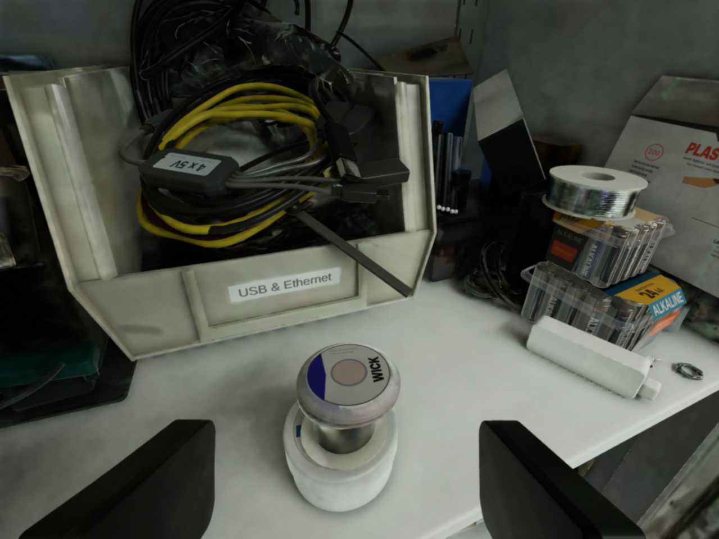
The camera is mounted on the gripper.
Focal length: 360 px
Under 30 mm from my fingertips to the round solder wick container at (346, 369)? No.
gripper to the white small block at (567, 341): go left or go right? right
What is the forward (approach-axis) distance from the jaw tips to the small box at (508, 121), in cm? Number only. 21.2
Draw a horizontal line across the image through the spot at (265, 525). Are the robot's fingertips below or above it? Above.
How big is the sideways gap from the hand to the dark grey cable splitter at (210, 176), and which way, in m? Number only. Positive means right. -0.079
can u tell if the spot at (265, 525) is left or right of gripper left
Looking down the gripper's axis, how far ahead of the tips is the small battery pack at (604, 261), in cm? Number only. 15.6
